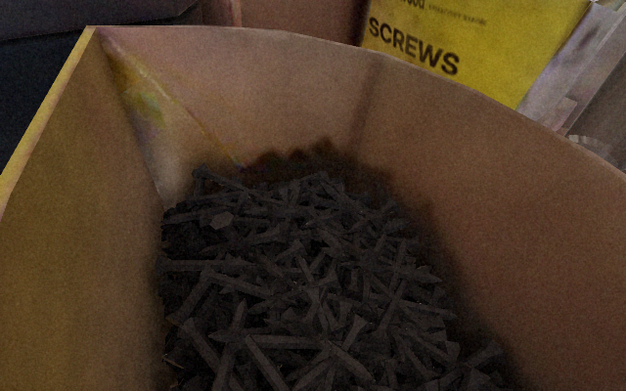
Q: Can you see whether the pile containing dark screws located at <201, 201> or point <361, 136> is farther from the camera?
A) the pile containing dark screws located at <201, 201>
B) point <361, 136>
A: B)
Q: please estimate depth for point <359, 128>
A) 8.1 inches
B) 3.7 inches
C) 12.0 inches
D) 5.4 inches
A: D)
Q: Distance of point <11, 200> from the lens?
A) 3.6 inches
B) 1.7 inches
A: B)
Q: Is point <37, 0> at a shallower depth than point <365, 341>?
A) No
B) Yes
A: A)
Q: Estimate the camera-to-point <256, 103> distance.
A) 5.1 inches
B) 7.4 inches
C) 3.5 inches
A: A)
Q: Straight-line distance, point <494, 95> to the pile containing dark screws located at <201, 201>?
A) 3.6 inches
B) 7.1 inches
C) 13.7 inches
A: B)
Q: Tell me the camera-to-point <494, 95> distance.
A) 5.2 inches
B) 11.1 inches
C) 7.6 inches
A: C)
